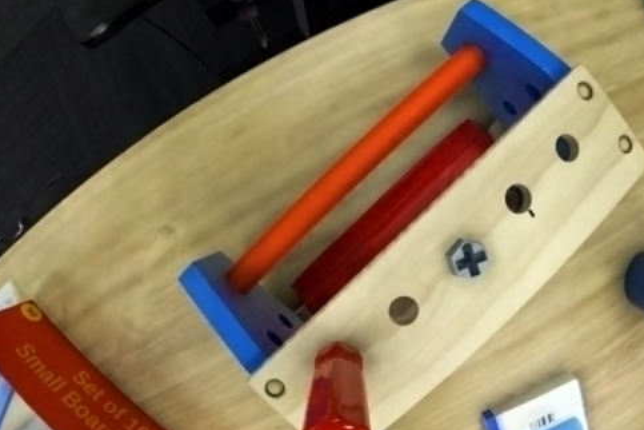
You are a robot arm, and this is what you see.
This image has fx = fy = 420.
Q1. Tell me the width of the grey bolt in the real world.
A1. Looks like 0.021 m.

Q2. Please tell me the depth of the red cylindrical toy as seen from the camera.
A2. The red cylindrical toy sits about 0.152 m away.

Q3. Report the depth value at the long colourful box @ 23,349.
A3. That's 0.275 m.

